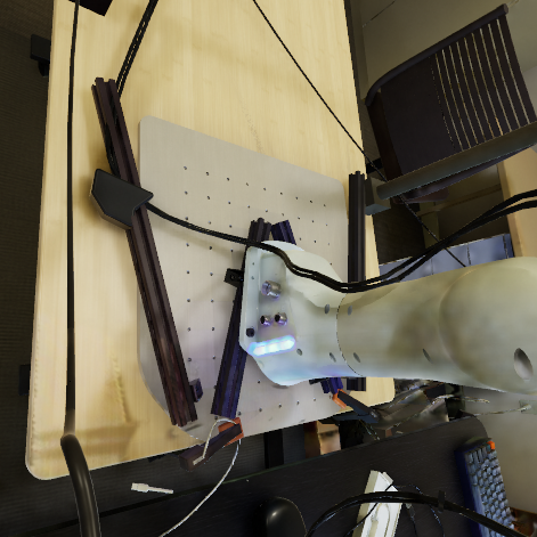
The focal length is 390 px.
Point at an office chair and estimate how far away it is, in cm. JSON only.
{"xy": [409, 129], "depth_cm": 147.4}
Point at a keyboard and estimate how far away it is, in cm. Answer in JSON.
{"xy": [473, 469], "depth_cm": 93.2}
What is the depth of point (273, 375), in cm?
56.2
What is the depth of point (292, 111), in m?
0.79
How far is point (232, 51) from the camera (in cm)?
71.7
